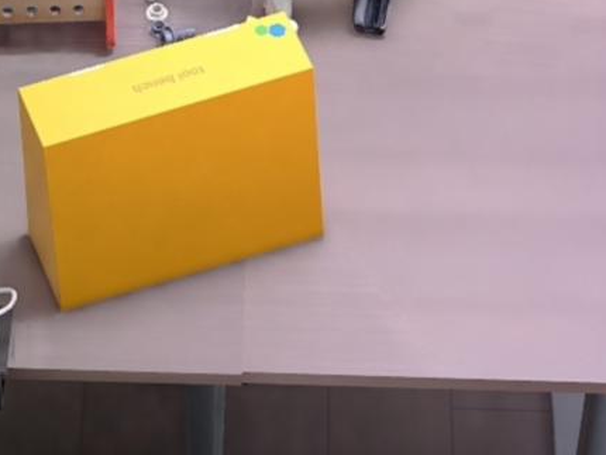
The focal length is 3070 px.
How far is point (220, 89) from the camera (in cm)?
408.8
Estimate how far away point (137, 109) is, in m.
4.067
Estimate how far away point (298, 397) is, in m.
4.978
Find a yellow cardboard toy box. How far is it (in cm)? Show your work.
Location: (241, 130)
Endpoints: (26, 203), (316, 119)
Size in the image = sqrt((316 - 26)^2 + (203 - 119)^2) = 302 px
Actual size: about 41.1 cm
Distance = focal length * actual size / size in the image = 3070 * 41.1 / 302 = 417.8 cm
